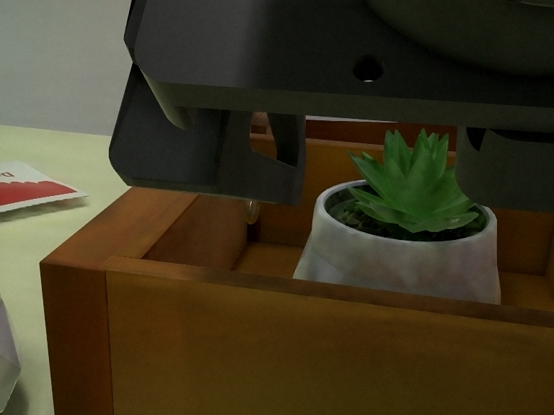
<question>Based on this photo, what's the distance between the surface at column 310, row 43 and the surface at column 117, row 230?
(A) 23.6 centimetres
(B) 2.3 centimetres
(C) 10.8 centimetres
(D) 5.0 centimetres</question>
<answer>(C)</answer>
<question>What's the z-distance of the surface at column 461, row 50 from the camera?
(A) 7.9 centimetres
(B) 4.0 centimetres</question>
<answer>(A)</answer>
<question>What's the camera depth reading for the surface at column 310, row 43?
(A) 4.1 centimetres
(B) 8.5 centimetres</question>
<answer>(B)</answer>
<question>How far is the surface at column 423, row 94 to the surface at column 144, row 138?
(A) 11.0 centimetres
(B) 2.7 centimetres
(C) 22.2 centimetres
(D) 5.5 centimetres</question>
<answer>(D)</answer>
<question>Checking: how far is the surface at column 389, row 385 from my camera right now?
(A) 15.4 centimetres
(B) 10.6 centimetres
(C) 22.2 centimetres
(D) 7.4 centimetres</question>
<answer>(A)</answer>
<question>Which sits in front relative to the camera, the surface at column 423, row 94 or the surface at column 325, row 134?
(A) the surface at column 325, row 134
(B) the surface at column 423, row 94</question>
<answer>(B)</answer>
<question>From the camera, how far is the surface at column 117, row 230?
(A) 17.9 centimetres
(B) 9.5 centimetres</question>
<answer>(A)</answer>
